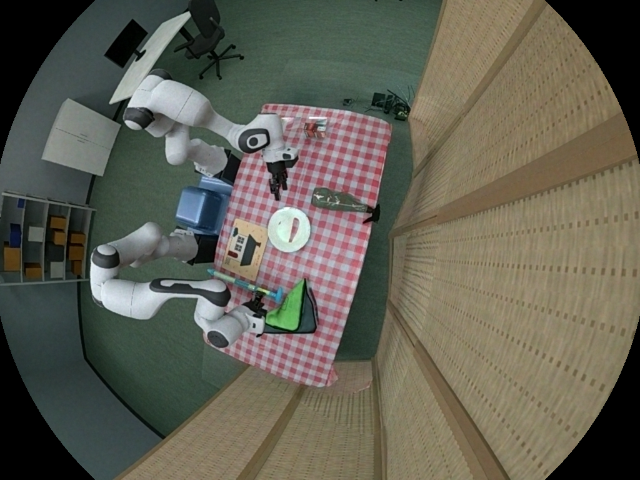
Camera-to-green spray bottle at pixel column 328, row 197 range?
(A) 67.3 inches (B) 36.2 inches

(B) 36.2 inches

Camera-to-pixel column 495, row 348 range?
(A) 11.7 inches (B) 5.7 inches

(A) 11.7 inches

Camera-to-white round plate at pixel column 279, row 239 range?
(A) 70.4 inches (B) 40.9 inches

(B) 40.9 inches

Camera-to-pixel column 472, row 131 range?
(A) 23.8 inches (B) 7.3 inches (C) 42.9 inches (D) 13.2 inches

(A) 23.8 inches

